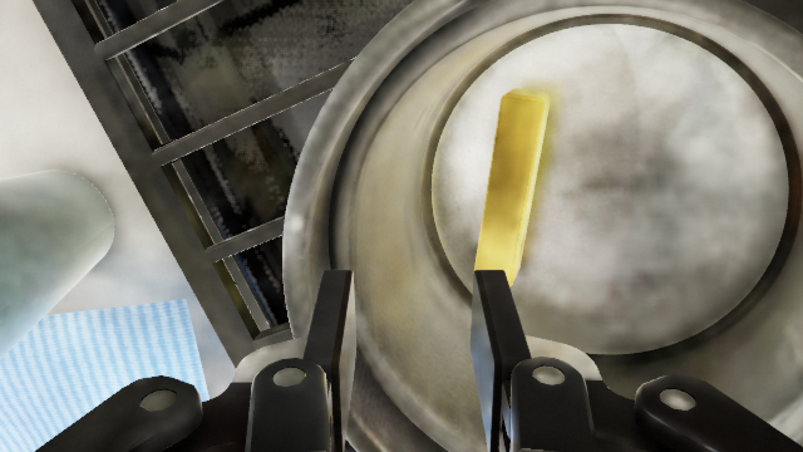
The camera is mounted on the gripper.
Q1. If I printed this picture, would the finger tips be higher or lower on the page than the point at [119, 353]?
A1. Higher.

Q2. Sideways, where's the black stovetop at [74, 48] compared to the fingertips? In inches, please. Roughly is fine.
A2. Left 6 inches.

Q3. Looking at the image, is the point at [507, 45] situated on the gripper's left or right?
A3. Right.

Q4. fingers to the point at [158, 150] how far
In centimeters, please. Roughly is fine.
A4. 19 centimeters.

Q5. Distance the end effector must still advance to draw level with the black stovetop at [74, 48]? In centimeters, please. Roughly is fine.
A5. 16 centimeters.

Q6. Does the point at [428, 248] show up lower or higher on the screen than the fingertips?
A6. Higher.

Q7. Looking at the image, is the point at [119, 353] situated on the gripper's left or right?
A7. Left.

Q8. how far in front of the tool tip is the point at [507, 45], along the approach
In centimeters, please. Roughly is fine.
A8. 12 centimeters.

